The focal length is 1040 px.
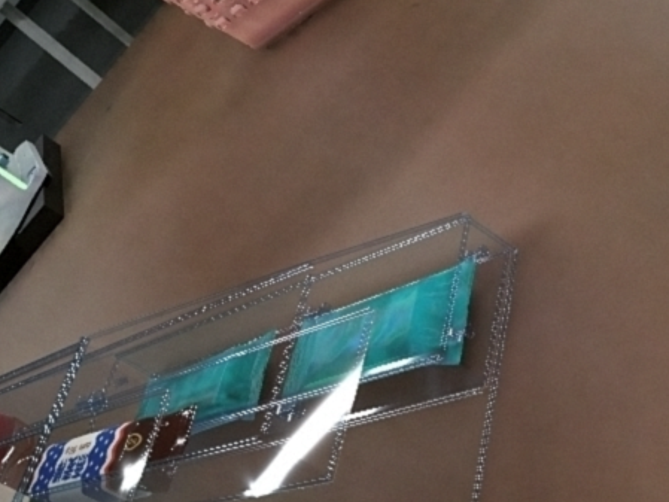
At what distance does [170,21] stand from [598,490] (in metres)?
0.902

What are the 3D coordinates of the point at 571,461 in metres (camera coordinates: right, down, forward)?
(0.089, 0.079, 0.389)

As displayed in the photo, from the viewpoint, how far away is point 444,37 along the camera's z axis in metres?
0.651

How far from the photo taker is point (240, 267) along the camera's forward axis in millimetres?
689

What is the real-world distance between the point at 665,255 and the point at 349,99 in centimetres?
33.7

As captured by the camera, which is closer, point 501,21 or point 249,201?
point 501,21

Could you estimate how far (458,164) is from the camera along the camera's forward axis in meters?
0.559

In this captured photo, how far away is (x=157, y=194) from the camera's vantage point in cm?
88.5

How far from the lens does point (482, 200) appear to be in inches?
20.64

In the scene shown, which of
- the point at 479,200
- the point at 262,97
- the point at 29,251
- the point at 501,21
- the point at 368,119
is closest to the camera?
the point at 479,200

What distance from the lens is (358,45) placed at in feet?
2.439

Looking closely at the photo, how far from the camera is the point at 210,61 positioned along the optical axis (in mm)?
975

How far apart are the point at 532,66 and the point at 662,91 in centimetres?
10.5

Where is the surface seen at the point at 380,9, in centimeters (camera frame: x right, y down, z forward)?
(3.3, -17.4, 74.9)

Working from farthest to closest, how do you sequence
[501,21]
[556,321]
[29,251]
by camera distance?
[29,251] > [501,21] > [556,321]

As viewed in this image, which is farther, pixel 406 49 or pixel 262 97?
pixel 262 97

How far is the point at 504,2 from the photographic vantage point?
618 millimetres

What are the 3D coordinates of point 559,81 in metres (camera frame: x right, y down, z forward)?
(0.115, -0.087, 0.530)

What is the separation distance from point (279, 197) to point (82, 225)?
0.350m

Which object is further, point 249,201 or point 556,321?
point 249,201

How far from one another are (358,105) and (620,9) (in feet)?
0.698

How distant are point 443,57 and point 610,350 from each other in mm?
285

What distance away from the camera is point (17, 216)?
1.045 meters
